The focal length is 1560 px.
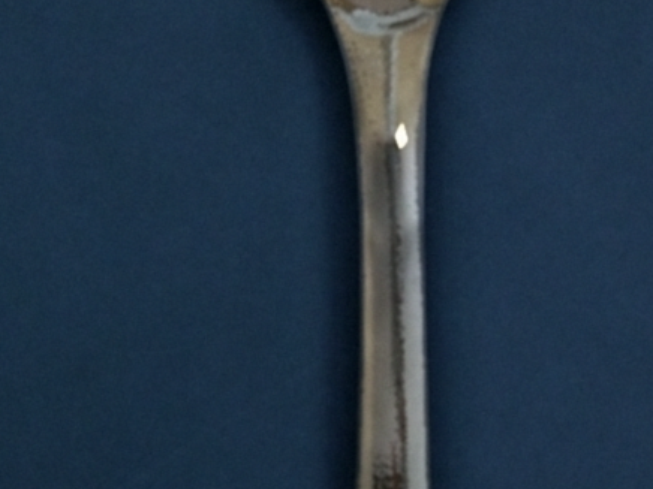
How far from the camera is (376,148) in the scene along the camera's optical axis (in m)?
0.132

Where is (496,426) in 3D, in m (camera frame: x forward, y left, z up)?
(0.137, -0.015, -0.016)

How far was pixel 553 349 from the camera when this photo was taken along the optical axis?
138mm

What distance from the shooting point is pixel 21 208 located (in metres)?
0.138

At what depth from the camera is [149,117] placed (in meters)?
0.140

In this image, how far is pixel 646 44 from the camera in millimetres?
143

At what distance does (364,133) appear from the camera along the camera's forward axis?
0.434 ft

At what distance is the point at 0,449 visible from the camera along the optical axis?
5.31 inches

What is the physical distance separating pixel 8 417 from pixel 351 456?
30 millimetres

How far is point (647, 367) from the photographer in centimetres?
13.8

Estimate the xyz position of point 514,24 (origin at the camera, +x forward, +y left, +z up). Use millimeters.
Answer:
(143, -17, 20)

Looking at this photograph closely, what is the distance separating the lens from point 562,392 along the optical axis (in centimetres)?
13.7

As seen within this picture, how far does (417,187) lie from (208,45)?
0.081ft

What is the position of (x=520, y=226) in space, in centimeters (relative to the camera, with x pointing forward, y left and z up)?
(14.0, -1.7, 0.2)
